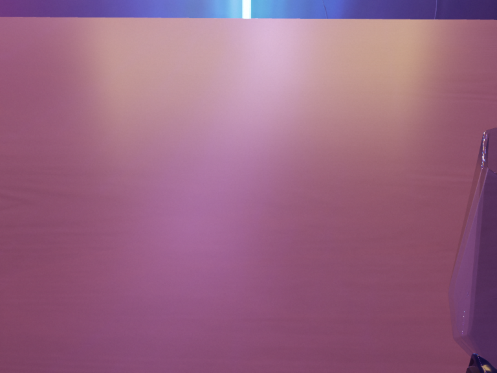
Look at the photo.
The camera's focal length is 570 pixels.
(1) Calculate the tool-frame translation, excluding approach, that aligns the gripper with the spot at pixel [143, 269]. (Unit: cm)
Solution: Left by 5.4 centimetres; down by 11.7 centimetres
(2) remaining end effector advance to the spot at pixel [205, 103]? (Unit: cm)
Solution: 39.5 centimetres
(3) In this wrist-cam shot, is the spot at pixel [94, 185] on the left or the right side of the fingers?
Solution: Left
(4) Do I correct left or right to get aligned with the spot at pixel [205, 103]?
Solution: Left
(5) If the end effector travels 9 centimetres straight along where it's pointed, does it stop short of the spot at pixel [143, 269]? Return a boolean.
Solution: True
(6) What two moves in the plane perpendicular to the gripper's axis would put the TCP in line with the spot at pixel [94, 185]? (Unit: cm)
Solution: Left by 10.2 centimetres; down by 10.8 centimetres
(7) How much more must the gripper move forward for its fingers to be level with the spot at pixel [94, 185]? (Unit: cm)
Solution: 26.9 centimetres
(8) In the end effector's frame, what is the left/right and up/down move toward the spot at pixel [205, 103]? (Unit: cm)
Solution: Left by 3.3 centimetres; down by 9.5 centimetres
